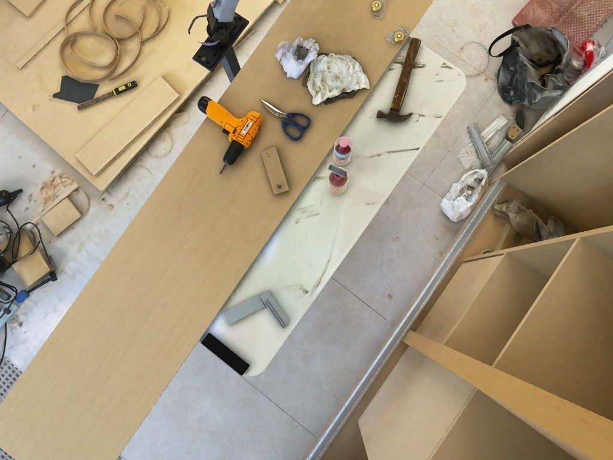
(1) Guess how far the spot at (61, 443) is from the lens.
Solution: 5.1 feet
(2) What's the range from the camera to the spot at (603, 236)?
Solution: 3.7 feet
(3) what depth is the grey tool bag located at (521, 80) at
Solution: 7.5 feet
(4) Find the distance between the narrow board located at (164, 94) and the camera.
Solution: 7.8 feet
